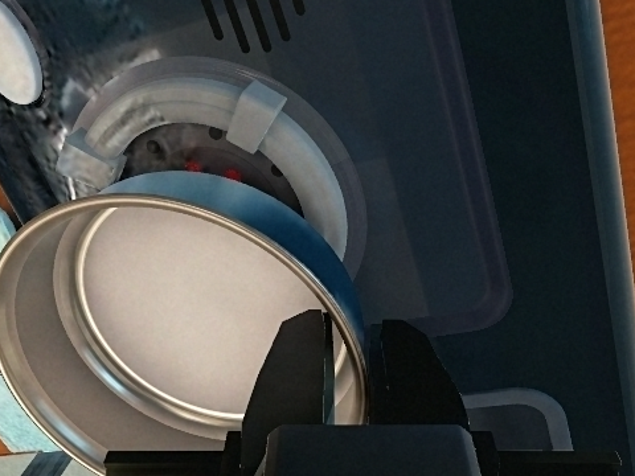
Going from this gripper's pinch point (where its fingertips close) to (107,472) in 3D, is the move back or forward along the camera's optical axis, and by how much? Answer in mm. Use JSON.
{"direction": "back", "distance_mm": 36}

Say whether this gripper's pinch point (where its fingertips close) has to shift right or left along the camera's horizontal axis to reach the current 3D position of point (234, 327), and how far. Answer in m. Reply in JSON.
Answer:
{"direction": "left", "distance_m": 0.032}

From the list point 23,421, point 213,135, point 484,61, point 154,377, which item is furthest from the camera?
point 23,421

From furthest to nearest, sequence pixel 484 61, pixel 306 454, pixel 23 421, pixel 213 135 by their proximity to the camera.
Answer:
1. pixel 23 421
2. pixel 213 135
3. pixel 484 61
4. pixel 306 454

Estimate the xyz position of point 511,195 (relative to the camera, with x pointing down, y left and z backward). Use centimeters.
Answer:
(-1.1, -5.0, -16.5)

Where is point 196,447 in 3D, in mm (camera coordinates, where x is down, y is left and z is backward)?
(63, 36, -193)

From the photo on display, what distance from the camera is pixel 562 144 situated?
0.512ft

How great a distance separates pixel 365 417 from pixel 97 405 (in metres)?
0.09

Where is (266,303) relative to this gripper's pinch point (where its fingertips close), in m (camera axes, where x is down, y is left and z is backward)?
(-0.012, 0.022, -0.012)

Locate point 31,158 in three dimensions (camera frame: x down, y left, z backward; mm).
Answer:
(-24, 85, -192)

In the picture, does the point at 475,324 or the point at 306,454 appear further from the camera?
the point at 475,324

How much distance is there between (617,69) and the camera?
0.607 ft

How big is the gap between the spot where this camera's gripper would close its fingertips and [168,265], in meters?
0.06

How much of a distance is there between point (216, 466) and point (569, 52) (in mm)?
119

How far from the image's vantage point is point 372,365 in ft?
0.46

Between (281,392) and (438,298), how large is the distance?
7.4 cm

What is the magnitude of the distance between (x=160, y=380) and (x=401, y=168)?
3.84 inches

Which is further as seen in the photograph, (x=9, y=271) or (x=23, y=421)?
(x=23, y=421)

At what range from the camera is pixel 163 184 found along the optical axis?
5.82 inches

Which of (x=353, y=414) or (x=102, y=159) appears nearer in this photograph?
(x=353, y=414)

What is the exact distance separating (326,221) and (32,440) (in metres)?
0.22

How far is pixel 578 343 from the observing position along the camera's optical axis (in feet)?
0.60

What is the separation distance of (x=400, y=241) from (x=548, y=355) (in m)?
0.06

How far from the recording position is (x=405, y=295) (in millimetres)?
189

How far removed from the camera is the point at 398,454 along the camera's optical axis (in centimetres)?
8.6

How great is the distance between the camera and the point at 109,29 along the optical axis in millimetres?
168

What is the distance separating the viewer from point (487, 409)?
244mm
